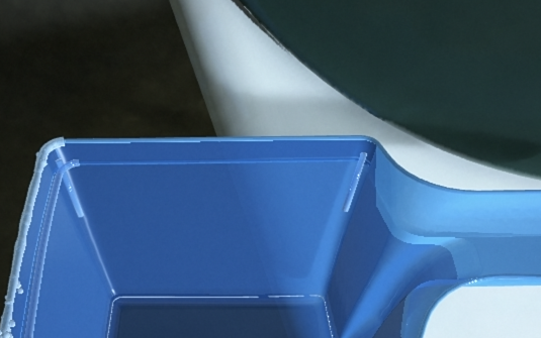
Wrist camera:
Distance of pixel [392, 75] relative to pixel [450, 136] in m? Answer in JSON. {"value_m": 0.02}
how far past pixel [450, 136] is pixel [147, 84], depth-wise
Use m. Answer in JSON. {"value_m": 1.05}
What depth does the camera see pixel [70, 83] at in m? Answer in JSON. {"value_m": 1.24}
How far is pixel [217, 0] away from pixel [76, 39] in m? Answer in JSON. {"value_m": 1.06}
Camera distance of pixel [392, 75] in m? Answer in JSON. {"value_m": 0.19}
